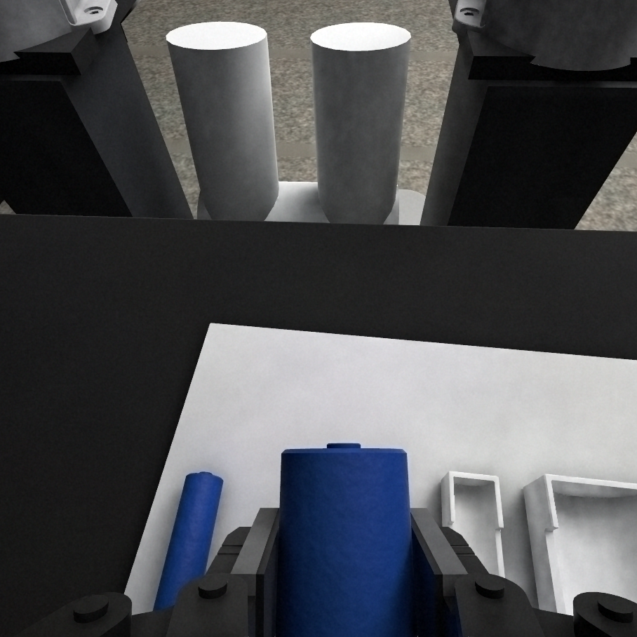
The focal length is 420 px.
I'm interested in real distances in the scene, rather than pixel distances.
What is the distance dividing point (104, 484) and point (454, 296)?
187 millimetres

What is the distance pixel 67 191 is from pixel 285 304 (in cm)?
37.7

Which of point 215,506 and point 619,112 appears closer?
point 215,506

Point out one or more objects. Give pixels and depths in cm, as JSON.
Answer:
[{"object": "thick blue cylinder", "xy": [345, 572], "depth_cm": 8.9}, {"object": "thin blue rod", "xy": [196, 532], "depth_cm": 15.0}]

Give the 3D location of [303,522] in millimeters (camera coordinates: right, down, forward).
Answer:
(-3, 45, 95)

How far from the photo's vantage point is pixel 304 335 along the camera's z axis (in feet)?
0.682

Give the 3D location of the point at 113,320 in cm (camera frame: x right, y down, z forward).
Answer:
(-10.7, 0.1, 22.5)

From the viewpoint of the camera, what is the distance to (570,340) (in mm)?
207

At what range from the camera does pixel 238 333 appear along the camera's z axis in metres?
0.210

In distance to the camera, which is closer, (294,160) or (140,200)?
(140,200)

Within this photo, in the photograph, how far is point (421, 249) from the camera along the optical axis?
244mm

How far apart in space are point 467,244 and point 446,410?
10.8 centimetres

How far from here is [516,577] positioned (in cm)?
14.9

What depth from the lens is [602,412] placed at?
0.180m

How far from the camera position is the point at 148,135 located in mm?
524

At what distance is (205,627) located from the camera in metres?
0.066

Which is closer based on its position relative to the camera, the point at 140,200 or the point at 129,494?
the point at 129,494

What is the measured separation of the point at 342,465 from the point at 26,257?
24.5 centimetres
